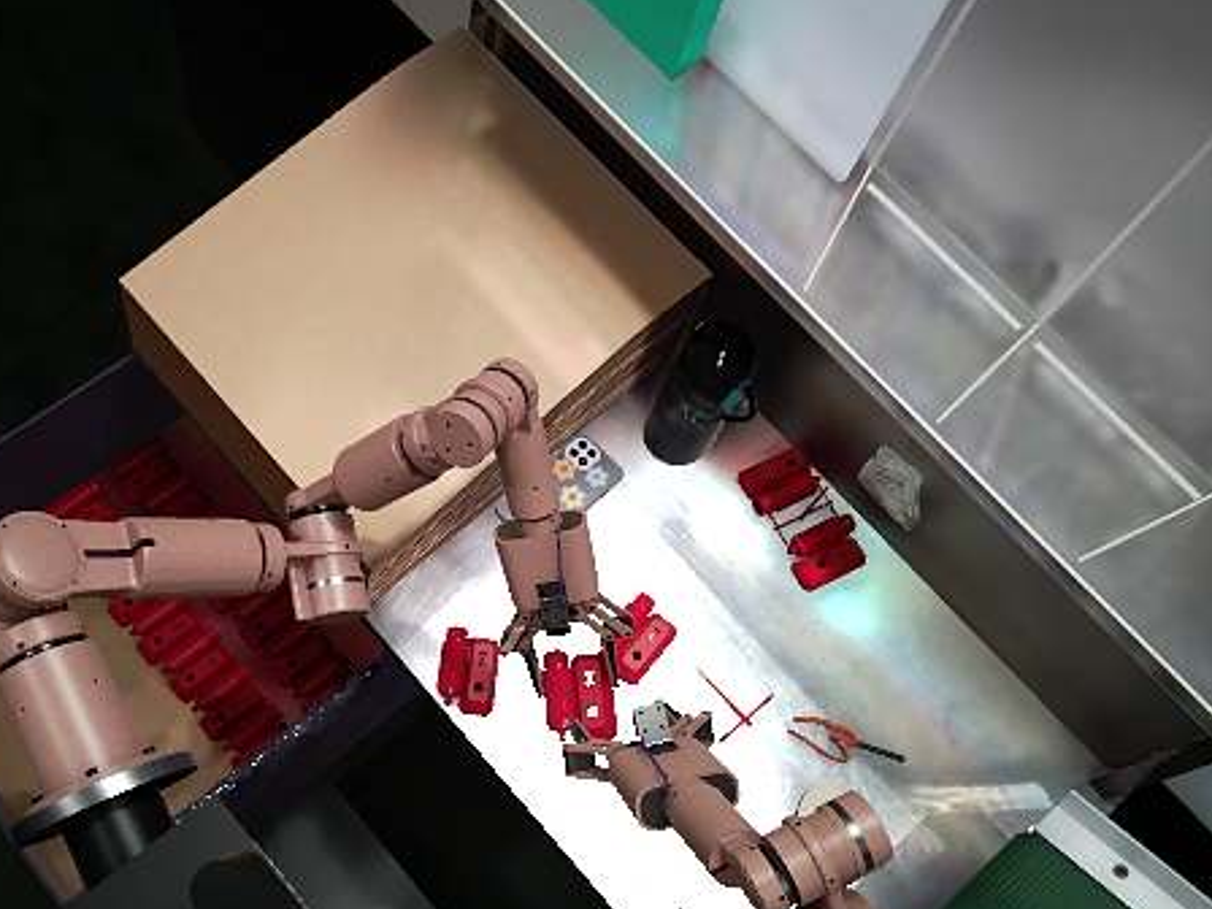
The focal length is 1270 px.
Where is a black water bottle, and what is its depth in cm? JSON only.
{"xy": [710, 353], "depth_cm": 140.0}
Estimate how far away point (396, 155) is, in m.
1.509
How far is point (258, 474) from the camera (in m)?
1.486
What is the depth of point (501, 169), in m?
1.511
